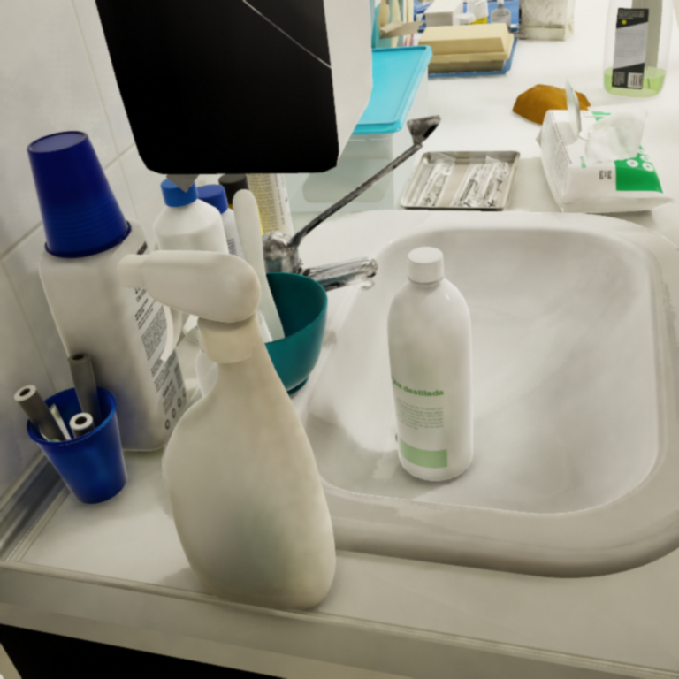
**Depth ordering question: the white spray bottle @ [252, 466] in front of the grey hollow cylinder @ [36, 416] relative to the camera?**
Yep

**Depth ordering question: the white round bottle @ [422, 411] in front of the upturned blue cup @ [59, 156] relative to the camera?**
Nope

**Depth ordering question: point [528, 543] in front of point [184, 14] relative to the camera?**
Nope

